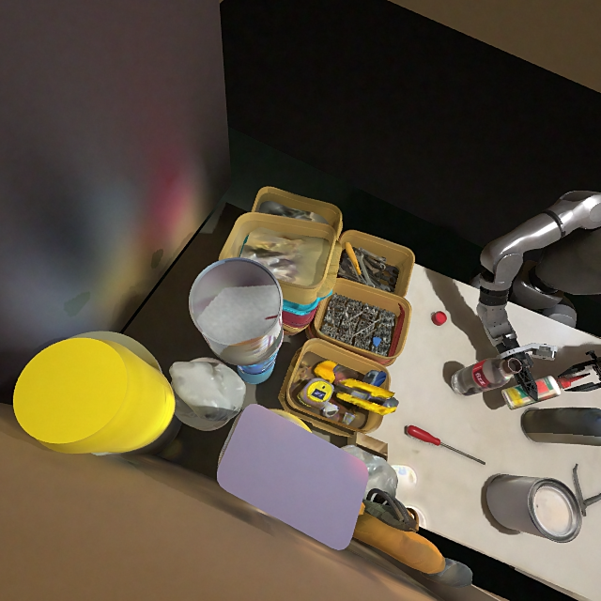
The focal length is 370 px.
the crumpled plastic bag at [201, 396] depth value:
53.7 centimeters
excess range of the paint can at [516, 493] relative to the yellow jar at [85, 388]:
37.1 centimeters
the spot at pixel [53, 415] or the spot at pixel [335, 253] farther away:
the spot at pixel [335, 253]
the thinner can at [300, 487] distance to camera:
39.2 centimeters
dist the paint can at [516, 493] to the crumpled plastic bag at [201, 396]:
65.7 centimeters
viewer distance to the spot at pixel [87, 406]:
35.8 centimeters
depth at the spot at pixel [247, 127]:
213.0 centimeters
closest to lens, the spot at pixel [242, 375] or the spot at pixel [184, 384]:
the spot at pixel [184, 384]
